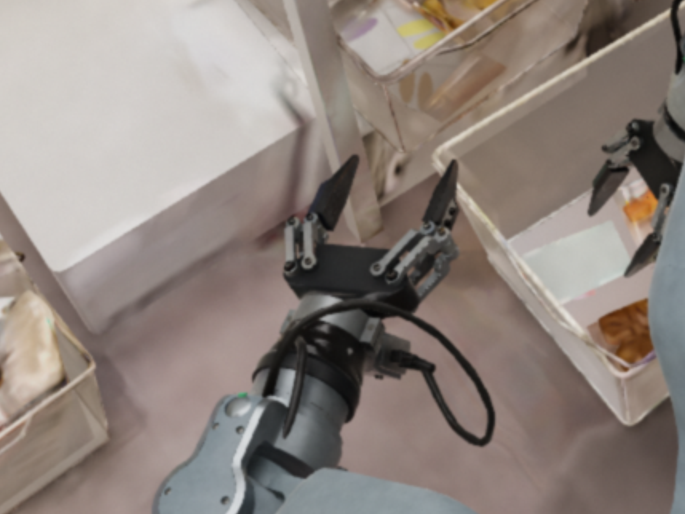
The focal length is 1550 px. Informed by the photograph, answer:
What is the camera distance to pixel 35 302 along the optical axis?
123.0 centimetres

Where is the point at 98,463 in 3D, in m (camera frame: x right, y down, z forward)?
(-0.208, 0.176, 1.349)

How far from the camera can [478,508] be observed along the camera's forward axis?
127.6 cm

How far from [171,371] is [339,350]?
1.443ft

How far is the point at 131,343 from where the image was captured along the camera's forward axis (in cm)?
140.2

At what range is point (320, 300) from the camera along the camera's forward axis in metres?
0.991

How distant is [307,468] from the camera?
93.1cm

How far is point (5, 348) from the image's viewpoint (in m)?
1.227

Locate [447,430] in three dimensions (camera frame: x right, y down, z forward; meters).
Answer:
(0.089, 0.146, 1.314)

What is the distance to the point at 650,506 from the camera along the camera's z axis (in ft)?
4.115

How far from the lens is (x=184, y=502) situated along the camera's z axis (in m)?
0.886

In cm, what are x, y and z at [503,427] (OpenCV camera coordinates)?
(13.6, 14.3, 130.8)

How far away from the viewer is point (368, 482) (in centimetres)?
80.7

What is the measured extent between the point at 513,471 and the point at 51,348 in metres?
0.387
